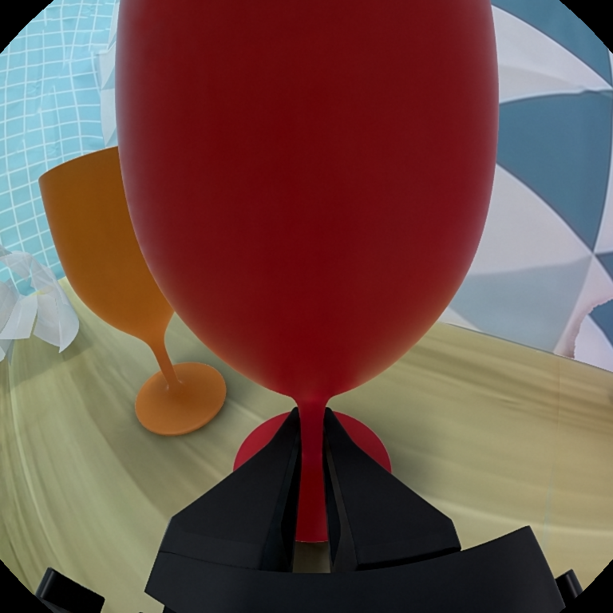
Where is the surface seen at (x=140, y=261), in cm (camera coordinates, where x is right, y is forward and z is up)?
(-7.3, 10.4, 2.0)

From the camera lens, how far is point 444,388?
0.186m

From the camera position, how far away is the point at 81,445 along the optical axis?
13.3cm

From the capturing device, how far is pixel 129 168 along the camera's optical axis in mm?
29

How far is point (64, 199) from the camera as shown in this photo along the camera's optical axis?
0.244 ft

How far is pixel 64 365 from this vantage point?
205 millimetres

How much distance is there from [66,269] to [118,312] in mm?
35

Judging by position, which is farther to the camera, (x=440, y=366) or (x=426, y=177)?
(x=440, y=366)

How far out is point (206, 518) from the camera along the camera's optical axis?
38 mm

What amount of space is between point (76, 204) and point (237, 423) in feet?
0.514

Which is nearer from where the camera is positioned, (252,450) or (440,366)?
(252,450)

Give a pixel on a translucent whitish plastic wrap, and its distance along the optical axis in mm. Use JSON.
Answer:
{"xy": [60, 331], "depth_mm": 246}

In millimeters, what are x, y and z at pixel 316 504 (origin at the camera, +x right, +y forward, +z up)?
(4, 94, -83)

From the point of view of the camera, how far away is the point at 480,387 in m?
0.181

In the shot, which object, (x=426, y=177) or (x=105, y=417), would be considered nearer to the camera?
(x=426, y=177)

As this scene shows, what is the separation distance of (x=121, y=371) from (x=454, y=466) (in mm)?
273

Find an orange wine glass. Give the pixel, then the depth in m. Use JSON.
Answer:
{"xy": [171, 392], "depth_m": 0.176}

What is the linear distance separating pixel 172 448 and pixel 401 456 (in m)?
0.144

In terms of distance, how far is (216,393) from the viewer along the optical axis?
18.6 cm
